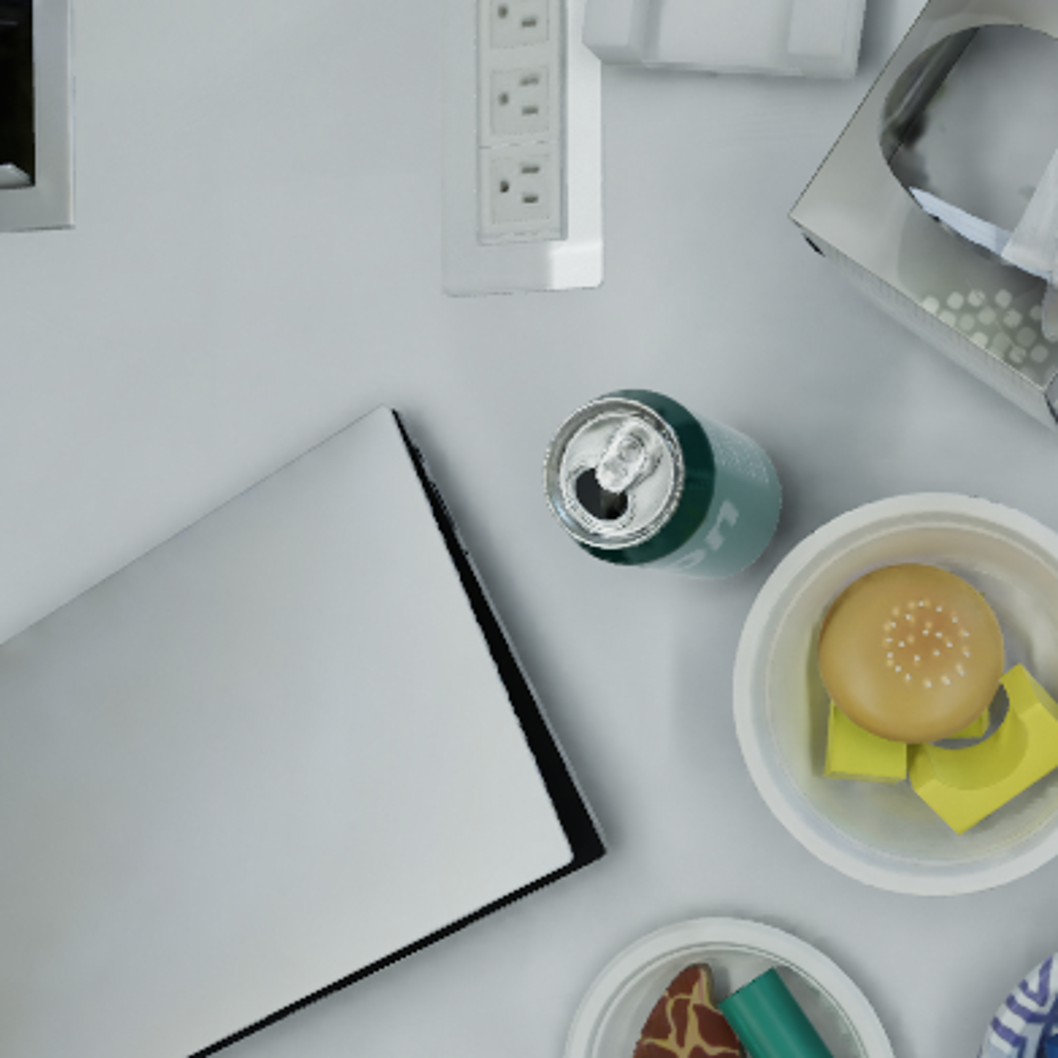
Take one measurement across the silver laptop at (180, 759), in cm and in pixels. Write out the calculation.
Actual size: about 23.0 cm
Endpoints: (94, 587), (305, 1008)
Size in pixels = sqrt((305 - 94)^2 + (1008 - 587)^2) = 471 px
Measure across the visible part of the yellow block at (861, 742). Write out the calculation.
Actual size: about 3.1 cm
Endpoints: (828, 739), (906, 747)
Size in pixels = sqrt((906 - 828)^2 + (747 - 739)^2) = 78 px
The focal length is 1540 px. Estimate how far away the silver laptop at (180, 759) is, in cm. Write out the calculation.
Distance = focal length * actual size / size in pixels = 1540 * 23.0 / 471 = 75.2 cm
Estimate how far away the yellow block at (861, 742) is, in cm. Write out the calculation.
Distance = focal length * actual size / size in pixels = 1540 * 3.1 / 78 = 61.2 cm
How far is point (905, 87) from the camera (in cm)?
53.4
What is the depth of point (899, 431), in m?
0.647
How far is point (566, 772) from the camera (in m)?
0.682
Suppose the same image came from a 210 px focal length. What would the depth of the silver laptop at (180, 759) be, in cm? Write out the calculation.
Distance = focal length * actual size / size in pixels = 210 * 23.0 / 471 = 10.3 cm
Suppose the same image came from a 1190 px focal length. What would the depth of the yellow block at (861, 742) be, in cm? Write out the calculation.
Distance = focal length * actual size / size in pixels = 1190 * 3.1 / 78 = 47.3 cm
